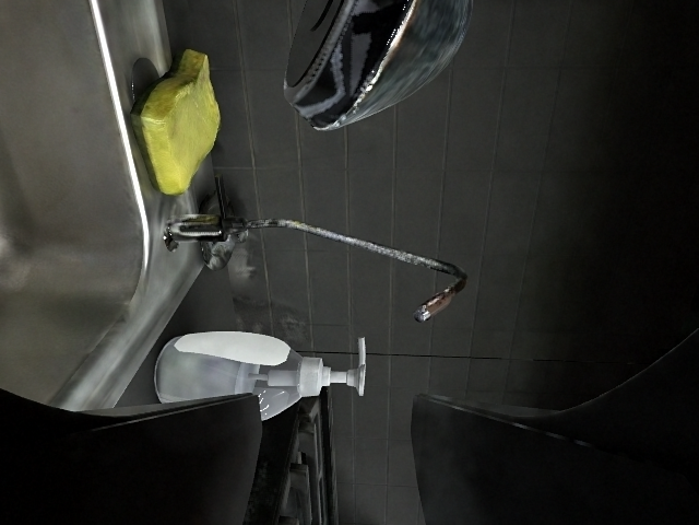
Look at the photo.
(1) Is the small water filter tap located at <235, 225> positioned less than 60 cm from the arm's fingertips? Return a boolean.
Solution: True
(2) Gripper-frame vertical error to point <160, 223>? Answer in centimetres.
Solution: In the gripper's frame, the vertical correction needed to align with point <160, 223> is 8.9 cm down.
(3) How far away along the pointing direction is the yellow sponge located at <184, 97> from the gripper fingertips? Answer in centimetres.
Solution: Approximately 29.4 cm.
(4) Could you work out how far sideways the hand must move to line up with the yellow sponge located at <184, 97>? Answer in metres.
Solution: 0.117 m to the left, roughly.
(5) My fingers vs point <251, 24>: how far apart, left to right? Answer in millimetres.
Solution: Looks like 85 mm to the left.
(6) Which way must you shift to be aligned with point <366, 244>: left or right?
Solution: right
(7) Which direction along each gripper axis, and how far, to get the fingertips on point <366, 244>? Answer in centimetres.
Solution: The hand-frame displacement from the fingertips to point <366, 244> is 1.5 cm to the right, 9.1 cm down and 25.1 cm forward.
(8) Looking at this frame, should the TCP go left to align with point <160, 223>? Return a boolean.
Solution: True
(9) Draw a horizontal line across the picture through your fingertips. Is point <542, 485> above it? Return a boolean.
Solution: False.
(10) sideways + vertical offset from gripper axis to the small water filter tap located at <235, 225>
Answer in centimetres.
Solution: Move 9.0 cm to the left and 9.5 cm down.
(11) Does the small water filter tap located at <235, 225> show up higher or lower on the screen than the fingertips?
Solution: In the camera image, the small water filter tap located at <235, 225> appears higher than the fingertips.
